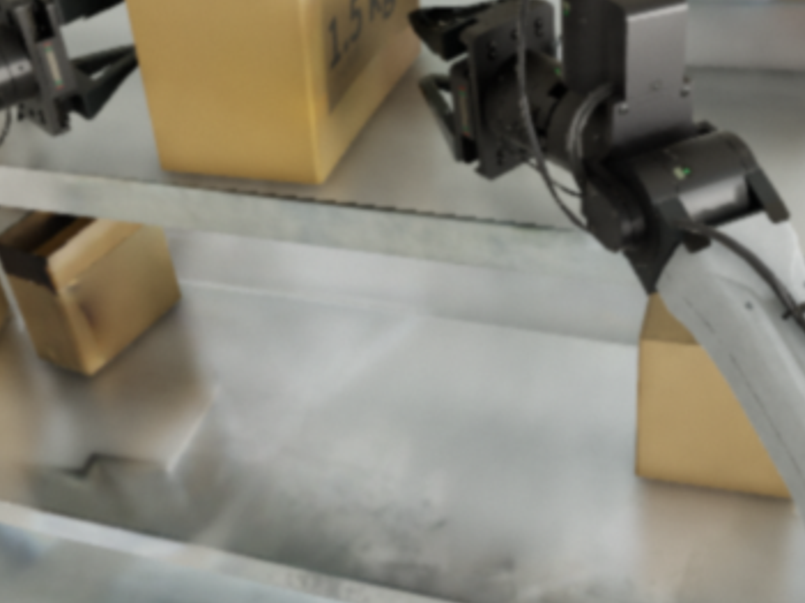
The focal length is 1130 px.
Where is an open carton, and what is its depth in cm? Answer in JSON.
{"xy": [47, 265], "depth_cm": 118.2}
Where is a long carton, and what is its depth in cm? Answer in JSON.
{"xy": [238, 90], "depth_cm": 75.6}
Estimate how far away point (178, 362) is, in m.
1.288
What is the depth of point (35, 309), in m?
1.249
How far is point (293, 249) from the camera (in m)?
1.342
